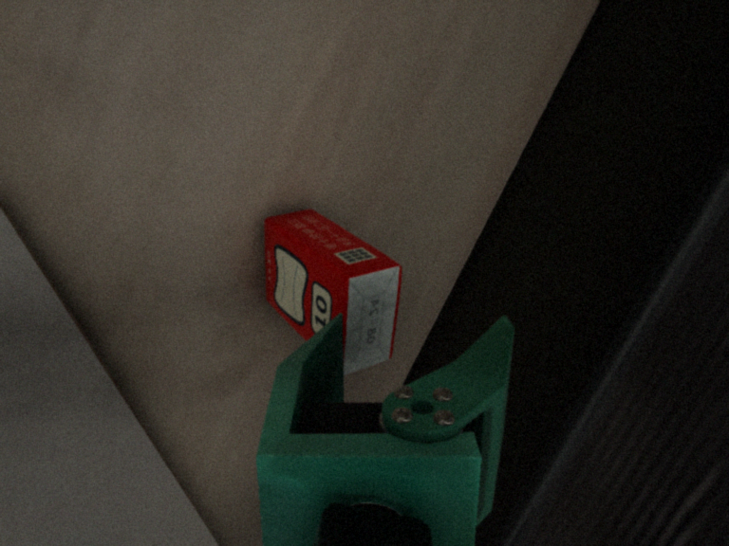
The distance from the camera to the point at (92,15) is 19.7 cm.
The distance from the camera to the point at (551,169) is 32.7 cm.
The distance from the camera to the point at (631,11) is 31.1 cm.
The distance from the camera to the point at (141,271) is 24.7 cm.
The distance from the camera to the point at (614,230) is 29.1 cm.
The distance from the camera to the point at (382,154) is 28.9 cm.
